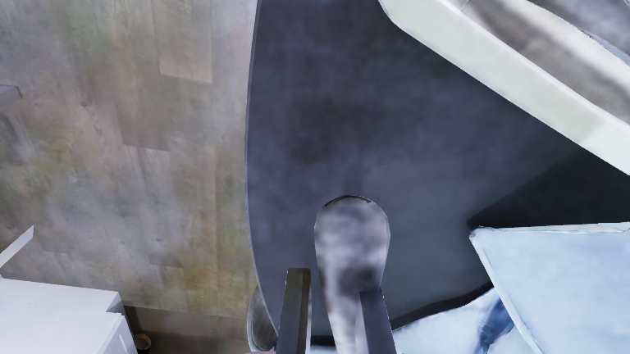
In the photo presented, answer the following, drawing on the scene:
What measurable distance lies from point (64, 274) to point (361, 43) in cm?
182.9

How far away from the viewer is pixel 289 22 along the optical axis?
11.1 cm

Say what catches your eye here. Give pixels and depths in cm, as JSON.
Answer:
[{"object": "spoon", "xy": [360, 232], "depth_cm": 7.3}]

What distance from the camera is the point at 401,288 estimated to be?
20.6cm

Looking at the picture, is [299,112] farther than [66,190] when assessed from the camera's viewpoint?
No

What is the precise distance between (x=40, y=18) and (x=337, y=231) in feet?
3.576

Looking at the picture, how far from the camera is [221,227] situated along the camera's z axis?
1.196 meters

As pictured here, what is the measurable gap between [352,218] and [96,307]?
178.6cm

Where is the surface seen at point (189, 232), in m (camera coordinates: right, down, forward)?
(-0.517, 0.229, 1.215)

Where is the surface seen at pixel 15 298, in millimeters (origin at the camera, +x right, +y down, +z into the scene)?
(-1384, 562, 1357)

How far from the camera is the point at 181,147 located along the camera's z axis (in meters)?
0.983

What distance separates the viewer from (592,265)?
13.4 centimetres

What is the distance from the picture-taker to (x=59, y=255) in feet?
4.312

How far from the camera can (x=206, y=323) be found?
5.329 ft

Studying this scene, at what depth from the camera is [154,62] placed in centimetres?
82.8

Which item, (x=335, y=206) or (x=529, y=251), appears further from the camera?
(x=529, y=251)

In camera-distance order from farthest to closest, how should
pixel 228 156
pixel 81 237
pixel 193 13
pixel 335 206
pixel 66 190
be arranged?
pixel 81 237
pixel 66 190
pixel 228 156
pixel 193 13
pixel 335 206

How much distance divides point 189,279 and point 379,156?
58.56 inches
